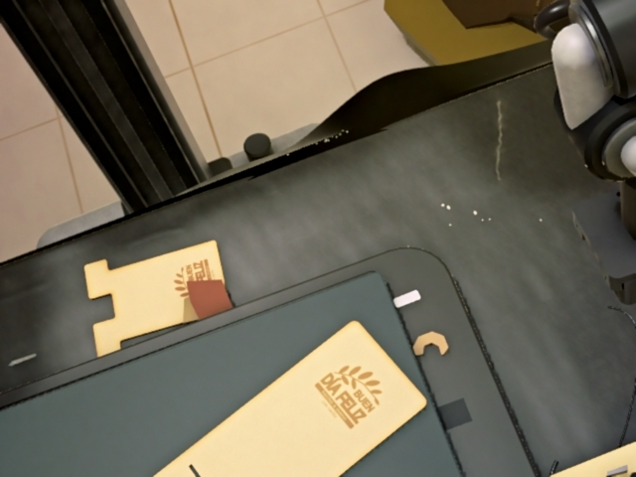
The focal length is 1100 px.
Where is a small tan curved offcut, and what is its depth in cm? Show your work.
Location: (436, 339)
Edges: (414, 344), (446, 343)
Size in the image = sqrt((446 - 414)**2 + (344 - 343)**2) = 32 px
Actual size ~ 2.4 cm
Distance from the camera = focal length * actual size / size in the image = 1100 * 2.4 / 32 = 82.5 cm
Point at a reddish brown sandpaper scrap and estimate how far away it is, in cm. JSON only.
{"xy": [204, 301], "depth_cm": 85.6}
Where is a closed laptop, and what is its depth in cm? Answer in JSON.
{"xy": [178, 390], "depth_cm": 80.7}
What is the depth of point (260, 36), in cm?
191.3
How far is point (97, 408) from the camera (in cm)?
81.1
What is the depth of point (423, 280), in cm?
83.0
